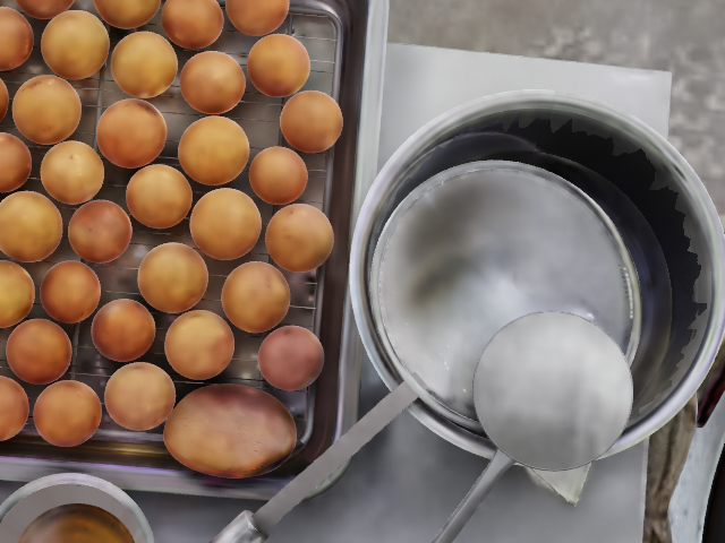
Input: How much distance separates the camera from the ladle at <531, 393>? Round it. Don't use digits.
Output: Forty inches.
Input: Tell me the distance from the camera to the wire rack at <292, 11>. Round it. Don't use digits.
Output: Forty-five inches.
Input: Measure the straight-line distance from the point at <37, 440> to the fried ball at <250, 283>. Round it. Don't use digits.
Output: Six inches.
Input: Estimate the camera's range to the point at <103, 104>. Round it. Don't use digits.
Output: Forty-five inches.
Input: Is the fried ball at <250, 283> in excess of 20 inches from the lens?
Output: Yes.
